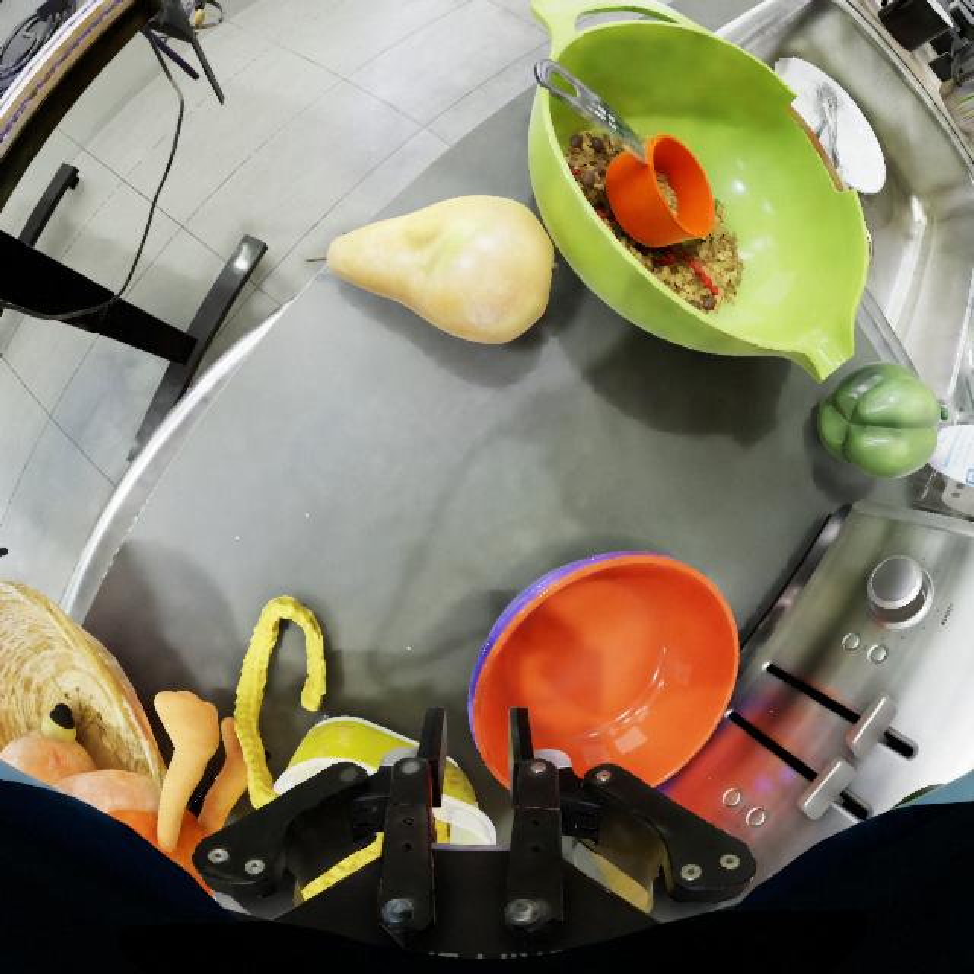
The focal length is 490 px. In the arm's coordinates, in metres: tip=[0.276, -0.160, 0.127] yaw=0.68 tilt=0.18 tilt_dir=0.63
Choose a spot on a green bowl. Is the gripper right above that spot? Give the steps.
Green bowl: pixel (732, 110)
Where the gripper would land: (453, 651)
Error right in the image ~ 0.160 m
Error up in the image ~ 0.318 m
Image right, in the arm's axes = (cos(yaw), sin(yaw)) = (cos(0.68), sin(0.68)) = (0.778, 0.629)
Image up, in the arm's axes = (-sin(yaw), cos(yaw)) = (-0.629, 0.778)
Move = error right * image right + error up * image up = 0.160 * (0.778, 0.629) + 0.318 * (-0.629, 0.778) = (-0.076, 0.348) m
Goal = tip + move = (0.276, -0.160) + (-0.076, 0.348) = (0.200, 0.188) m
Distance to move = sqrt((-0.076)**2 + 0.348**2) = 0.356 m
Lined up (within 0.02 m)? 0.356 >= 0.02, so no
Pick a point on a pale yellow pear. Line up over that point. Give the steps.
Pale yellow pear: pixel (448, 268)
Where the gripper would land: (453, 651)
Error right in the image ~ -0.008 m
Error up in the image ~ 0.176 m
Image right, in the arm's axes = (cos(yaw), sin(yaw)) = (cos(0.68), sin(0.68)) = (0.778, 0.629)
Image up, in the arm's axes = (-sin(yaw), cos(yaw)) = (-0.629, 0.778)
Move = error right * image right + error up * image up = -0.008 * (0.778, 0.629) + 0.176 * (-0.629, 0.778) = (-0.117, 0.132) m
Goal = tip + move = (0.276, -0.160) + (-0.117, 0.132) = (0.159, -0.028) m
Distance to move = sqrt((-0.117)**2 + 0.132**2) = 0.176 m
Already lined up (within 0.02 m)? 0.176 >= 0.02, so no
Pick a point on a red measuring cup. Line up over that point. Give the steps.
Red measuring cup: pixel (658, 221)
Where the gripper would land: (453, 651)
Error right in the image ~ 0.097 m
Error up in the image ~ 0.223 m
Image right, in the arm's axes = (cos(yaw), sin(yaw)) = (cos(0.68), sin(0.68)) = (0.778, 0.629)
Image up, in the arm's axes = (-sin(yaw), cos(yaw)) = (-0.629, 0.778)
Move = error right * image right + error up * image up = 0.097 * (0.778, 0.629) + 0.223 * (-0.629, 0.778) = (-0.065, 0.235) m
Goal = tip + move = (0.276, -0.160) + (-0.065, 0.235) = (0.211, 0.075) m
Distance to move = sqrt((-0.065)**2 + 0.235**2) = 0.244 m
Already lined up (within 0.02 m)? 0.244 >= 0.02, so no
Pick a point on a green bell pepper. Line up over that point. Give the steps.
Green bell pepper: pixel (853, 417)
Where the gripper would land: (453, 651)
Error right in the image ~ 0.234 m
Error up in the image ~ 0.131 m
Image right, in the arm's axes = (cos(yaw), sin(yaw)) = (cos(0.68), sin(0.68)) = (0.778, 0.629)
Image up, in the arm's axes = (-sin(yaw), cos(yaw)) = (-0.629, 0.778)
Move = error right * image right + error up * image up = 0.234 * (0.778, 0.629) + 0.131 * (-0.629, 0.778) = (0.100, 0.249) m
Goal = tip + move = (0.276, -0.160) + (0.100, 0.249) = (0.376, 0.089) m
Distance to move = sqrt(0.100**2 + 0.249**2) = 0.268 m
Already lined up (within 0.02 m)? 0.268 >= 0.02, so no
